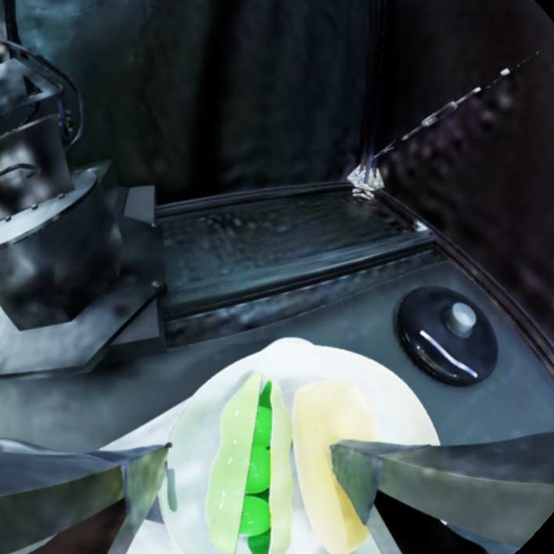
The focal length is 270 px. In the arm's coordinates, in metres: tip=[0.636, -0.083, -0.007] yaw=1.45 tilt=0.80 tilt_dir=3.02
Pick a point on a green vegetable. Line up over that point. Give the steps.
Green vegetable: at (255, 469)
Spot straight below the gripper: (250, 464)
Offset right in the image ≈ 0.001 m
Offset up in the image ≈ -0.002 m
Image right, in the arm's axes = (cos(yaw), sin(yaw)) = (cos(1.45), sin(1.45)) = (0.121, 0.993)
Image up, in the arm's axes = (-sin(yaw), cos(yaw)) = (-0.993, 0.121)
Move = offset right × image right + offset up × image up = 0.001 × (0.121, 0.993) + (-0.002) × (-0.993, 0.121) = (0.002, 0.001) m
New position = tip + move = (0.636, -0.083) + (0.002, 0.001) = (0.638, -0.082) m
Distance to move = √(0.002² + 0.001²) = 0.002 m
Already lined up (within 0.02 m)? 0.002 < 0.02, so yes
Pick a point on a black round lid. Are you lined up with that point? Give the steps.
Black round lid: at (443, 329)
Spot straight below the gripper: (250, 464)
Offset right in the image ≈ 0.162 m
Offset up in the image ≈ 0.089 m
Image right, in the arm's axes = (cos(yaw), sin(yaw)) = (cos(1.45), sin(1.45)) = (0.121, 0.993)
Image up, in the arm's axes = (-sin(yaw), cos(yaw)) = (-0.993, 0.121)
Move = offset right × image right + offset up × image up = 0.162 × (0.121, 0.993) + 0.089 × (-0.993, 0.121) = (-0.069, 0.172) m
New position = tip + move = (0.636, -0.083) + (-0.069, 0.172) = (0.567, 0.089) m
Distance to move = √((-0.069)² + 0.172²) = 0.185 m
Lined up (within 0.02 m)? 0.185 ≥ 0.02, so no
